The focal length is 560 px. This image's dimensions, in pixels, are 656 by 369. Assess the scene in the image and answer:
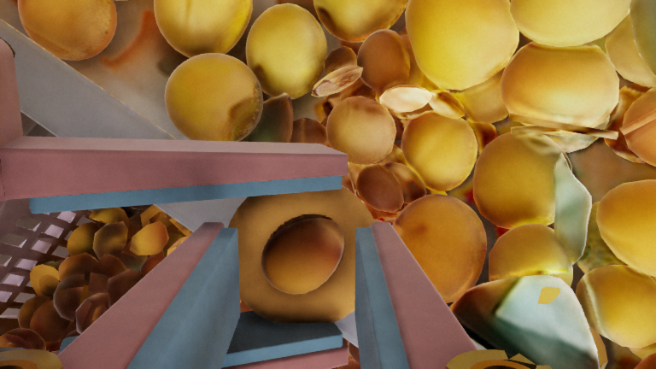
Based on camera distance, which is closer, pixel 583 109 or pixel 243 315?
pixel 243 315

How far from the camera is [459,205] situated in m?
0.199

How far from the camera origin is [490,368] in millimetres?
48

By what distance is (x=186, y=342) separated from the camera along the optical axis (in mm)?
72

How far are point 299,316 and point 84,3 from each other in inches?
6.33

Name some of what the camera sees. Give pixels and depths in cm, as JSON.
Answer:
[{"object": "yellow apricot", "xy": [208, 99], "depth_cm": 20.1}]

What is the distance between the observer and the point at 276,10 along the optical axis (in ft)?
0.706

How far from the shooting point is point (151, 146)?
109 mm

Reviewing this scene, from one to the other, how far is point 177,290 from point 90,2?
0.179m

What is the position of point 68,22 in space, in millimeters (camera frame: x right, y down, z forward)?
(-101, -63, 216)

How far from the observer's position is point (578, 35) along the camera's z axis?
164 millimetres

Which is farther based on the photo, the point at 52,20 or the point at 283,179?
the point at 52,20

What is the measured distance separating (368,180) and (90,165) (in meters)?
0.121

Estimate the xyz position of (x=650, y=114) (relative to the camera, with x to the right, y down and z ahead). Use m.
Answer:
(0.097, -0.021, 0.167)

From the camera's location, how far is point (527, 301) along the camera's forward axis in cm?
17.8

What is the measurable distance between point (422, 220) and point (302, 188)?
0.293 feet

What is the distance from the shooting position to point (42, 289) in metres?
0.447

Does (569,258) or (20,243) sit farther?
(20,243)
